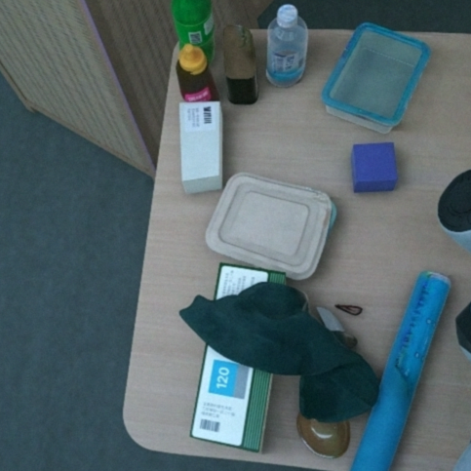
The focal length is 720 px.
the teal rimmed container near [364, 66], width
Tell me briefly.
121 mm, roughly.

distance from camera to the brown sauce bottle near [189, 59]? Answer in a sentence.
It's roughly 1054 mm from the lens.

Longest side of the white carton — how long? Tell me briefly.
138 mm end to end.

Could you tell me the width of the white carton? Tell me briefly.
Around 63 mm, I'd say.

Wider than 90 mm? I mean the beige lidded container near [269, 230]. (yes/no)
yes

Depth comparison between the long blue rolled package and the white carton: which is farther? Answer in a sentence.
That's the white carton.

